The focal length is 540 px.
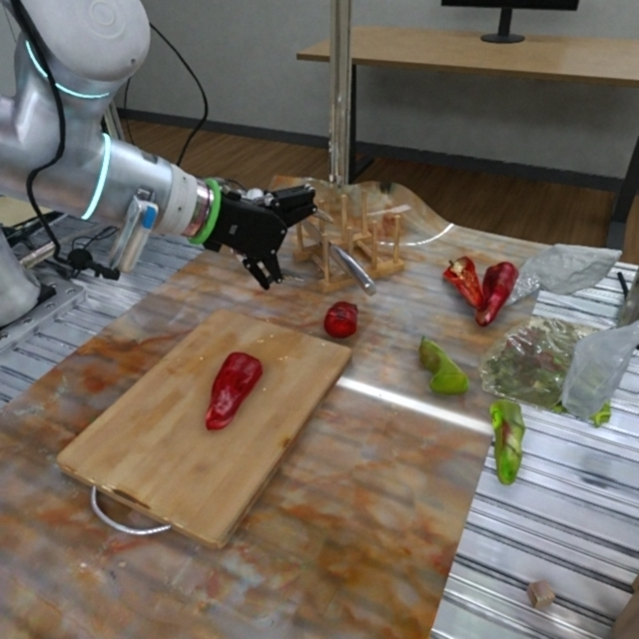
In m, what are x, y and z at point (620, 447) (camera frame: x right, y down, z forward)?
(0.357, 0.152, 0.646)

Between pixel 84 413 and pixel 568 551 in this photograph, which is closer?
pixel 568 551

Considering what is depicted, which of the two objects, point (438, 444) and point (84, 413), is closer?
point (438, 444)

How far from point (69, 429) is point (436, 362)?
48.8 centimetres

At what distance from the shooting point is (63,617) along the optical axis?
1.681 ft

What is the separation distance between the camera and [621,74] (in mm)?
2000

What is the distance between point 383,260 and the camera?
99.7 cm

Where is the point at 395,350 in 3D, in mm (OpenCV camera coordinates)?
(112, 46, 796)

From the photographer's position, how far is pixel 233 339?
804mm

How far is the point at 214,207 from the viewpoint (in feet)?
2.226

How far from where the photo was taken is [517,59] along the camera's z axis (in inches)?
87.86

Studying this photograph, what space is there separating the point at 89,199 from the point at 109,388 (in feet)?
0.914

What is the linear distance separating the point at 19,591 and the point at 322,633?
0.300 metres

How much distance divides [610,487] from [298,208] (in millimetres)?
516

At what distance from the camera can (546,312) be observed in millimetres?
859

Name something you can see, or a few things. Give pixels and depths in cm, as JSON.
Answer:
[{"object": "silver kitchen cleaver", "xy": [345, 260], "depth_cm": 82.7}, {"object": "short red pepper", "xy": [341, 324], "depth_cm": 80.2}, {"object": "wooden cutting board", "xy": [126, 441], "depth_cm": 65.7}, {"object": "translucent plastic bag", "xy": [560, 271], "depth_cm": 86.2}, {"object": "cut red pepper", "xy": [466, 283], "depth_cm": 90.1}, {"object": "wooden rack", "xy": [380, 272], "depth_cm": 94.3}]

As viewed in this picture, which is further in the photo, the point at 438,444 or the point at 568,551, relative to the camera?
the point at 438,444

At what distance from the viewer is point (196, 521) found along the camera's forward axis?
1.867 feet
